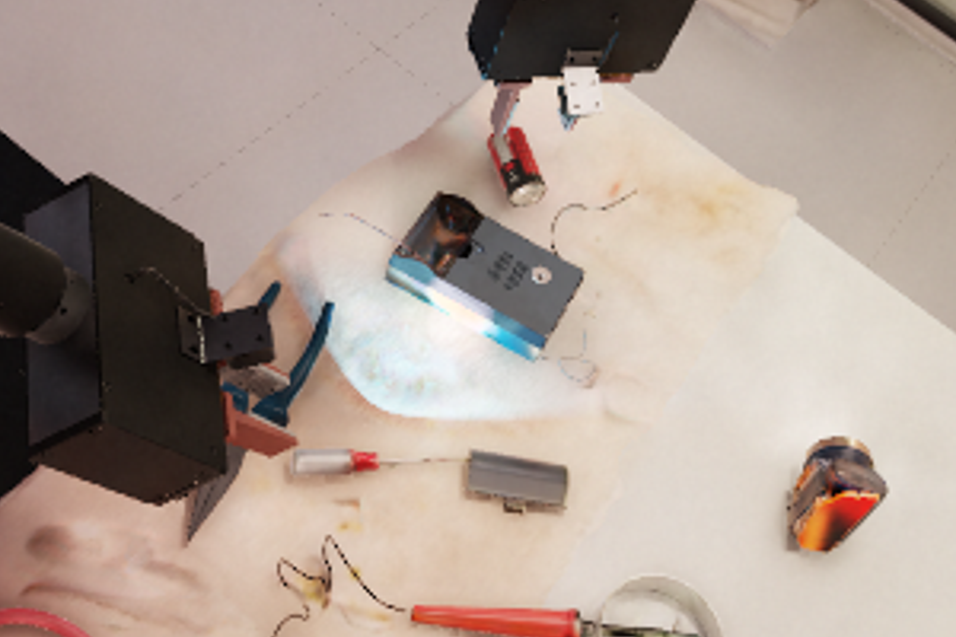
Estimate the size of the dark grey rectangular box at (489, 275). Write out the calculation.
Physical size ≈ 12.9 cm
Edge pixels: (407, 230), (563, 317)
Size in pixels = √((563 − 407)² + (317 − 230)²) = 179 px
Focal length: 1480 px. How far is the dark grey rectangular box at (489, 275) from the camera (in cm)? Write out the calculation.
Distance from the camera = focal length × physical size ÷ size in pixels = 1480 × 12.9 ÷ 179 = 106.7 cm
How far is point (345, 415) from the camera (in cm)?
99.5
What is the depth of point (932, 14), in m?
2.764
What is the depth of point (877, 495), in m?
1.013
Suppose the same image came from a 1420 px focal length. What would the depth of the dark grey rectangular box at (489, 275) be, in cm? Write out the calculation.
Distance from the camera = focal length × physical size ÷ size in pixels = 1420 × 12.9 ÷ 179 = 102.3 cm
